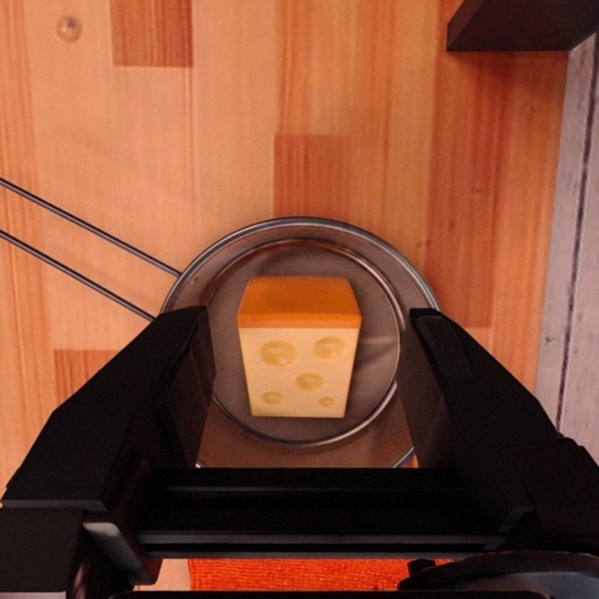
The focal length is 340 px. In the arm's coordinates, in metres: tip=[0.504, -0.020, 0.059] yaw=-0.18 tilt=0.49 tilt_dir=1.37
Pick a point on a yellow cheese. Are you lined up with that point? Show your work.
Yellow cheese: pixel (296, 347)
Where the gripper would land: (304, 332)
Gap right in the image ≈ -0.002 m
Gap up in the image ≈ -0.005 m
Image right, in the arm's axes = (cos(yaw), sin(yaw)) = (cos(-0.18), sin(-0.18)) = (0.984, -0.179)
Image up, in the arm's axes = (-sin(yaw), cos(yaw)) = (0.179, 0.984)
Move = gap right × image right + gap up × image up = -0.002 × (0.984, -0.179) + (-0.005) × (0.179, 0.984) = (-0.003, -0.005) m
New position = tip + move = (0.504, -0.020) + (-0.003, -0.005) = (0.501, -0.025) m
Distance to move = √((-0.003)² + (-0.005)²) = 0.006 m
Lined up (within 0.02 m)? 0.006 < 0.02, so yes
